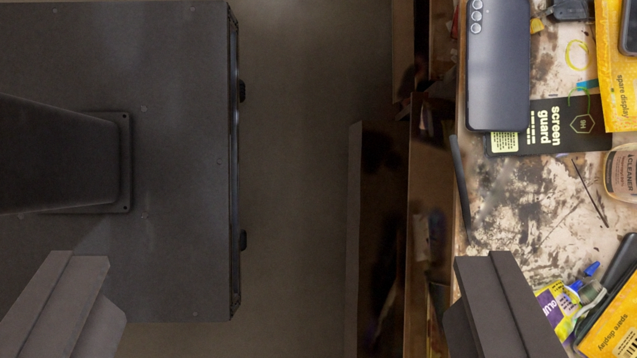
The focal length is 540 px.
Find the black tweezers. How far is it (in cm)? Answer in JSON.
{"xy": [463, 191], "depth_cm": 63.5}
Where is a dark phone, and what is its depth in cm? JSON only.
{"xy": [506, 35], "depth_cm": 63.0}
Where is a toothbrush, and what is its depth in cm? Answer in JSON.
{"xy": [592, 295], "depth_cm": 62.2}
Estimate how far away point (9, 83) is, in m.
0.955
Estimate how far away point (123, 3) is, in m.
0.953
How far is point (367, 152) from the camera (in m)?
1.120
